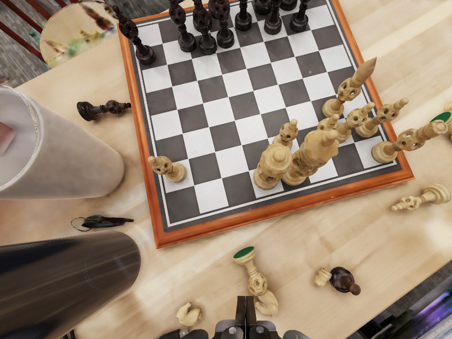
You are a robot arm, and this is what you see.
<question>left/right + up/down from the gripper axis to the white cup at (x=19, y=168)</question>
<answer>left 263mm and up 127mm</answer>
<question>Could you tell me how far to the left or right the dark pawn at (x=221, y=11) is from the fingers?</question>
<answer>left 33mm</answer>
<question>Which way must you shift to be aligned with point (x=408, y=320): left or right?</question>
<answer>right</answer>
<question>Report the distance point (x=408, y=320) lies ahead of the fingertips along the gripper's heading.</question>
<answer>235mm</answer>
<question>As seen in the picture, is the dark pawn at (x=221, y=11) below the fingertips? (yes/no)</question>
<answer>no</answer>
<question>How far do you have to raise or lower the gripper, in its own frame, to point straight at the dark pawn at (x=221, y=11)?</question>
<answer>up 338mm</answer>
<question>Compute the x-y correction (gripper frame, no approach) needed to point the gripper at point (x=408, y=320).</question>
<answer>right 336mm and down 150mm</answer>
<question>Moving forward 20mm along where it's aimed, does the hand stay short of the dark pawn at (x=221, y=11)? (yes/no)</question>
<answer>yes</answer>
